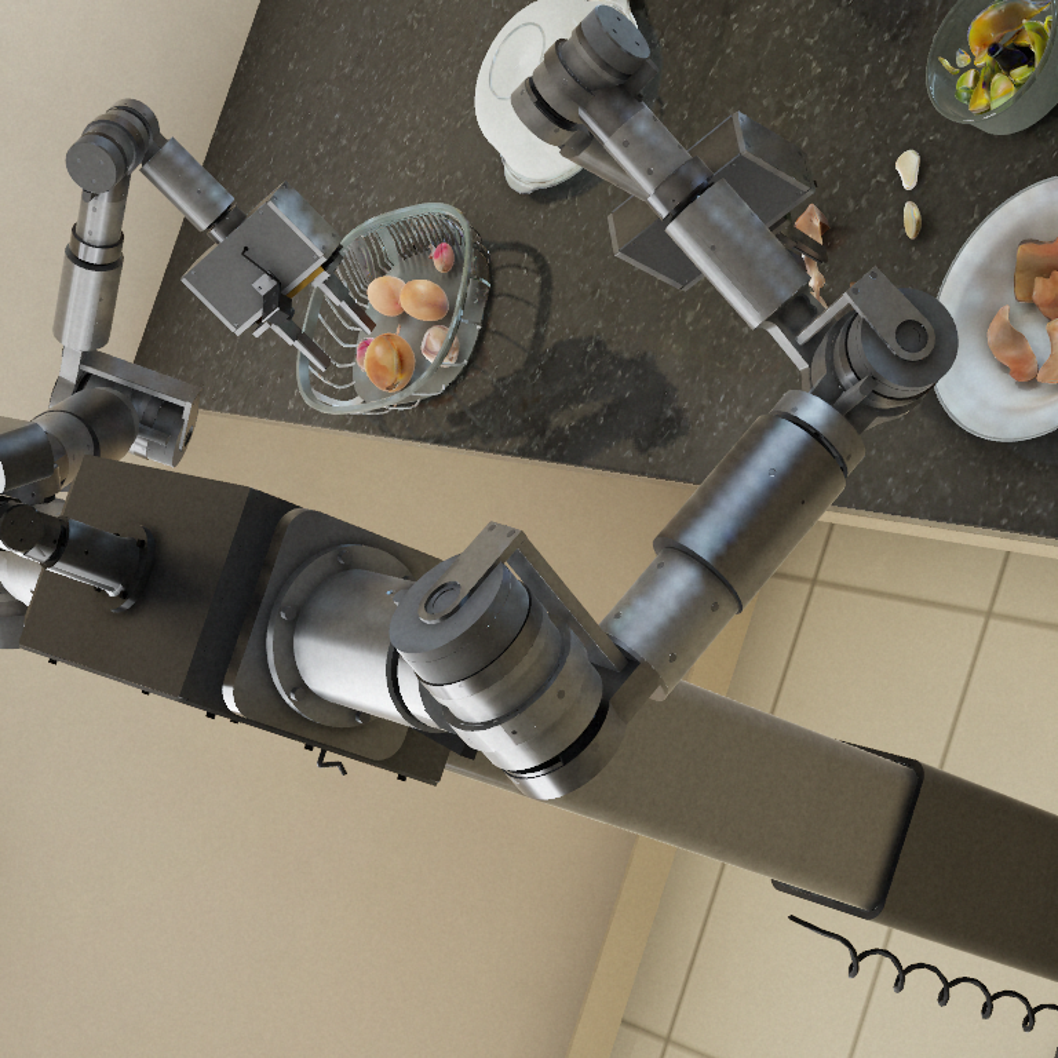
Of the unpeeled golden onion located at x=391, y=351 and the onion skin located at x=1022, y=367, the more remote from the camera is the unpeeled golden onion.
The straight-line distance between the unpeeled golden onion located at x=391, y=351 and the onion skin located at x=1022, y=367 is 0.8 metres.
